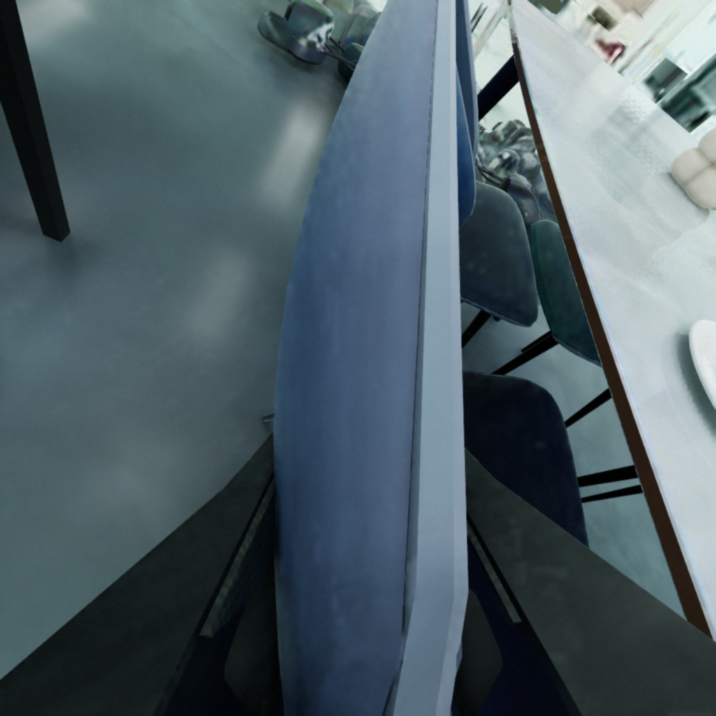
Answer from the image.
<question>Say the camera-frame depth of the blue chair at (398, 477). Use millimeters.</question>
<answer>38 mm</answer>
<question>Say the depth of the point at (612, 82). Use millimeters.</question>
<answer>726 mm</answer>
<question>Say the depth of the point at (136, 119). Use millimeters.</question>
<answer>1122 mm</answer>
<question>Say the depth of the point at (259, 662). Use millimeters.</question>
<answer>71 mm</answer>
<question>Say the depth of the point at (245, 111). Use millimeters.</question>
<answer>1367 mm</answer>
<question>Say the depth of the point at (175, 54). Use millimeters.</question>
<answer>1339 mm</answer>
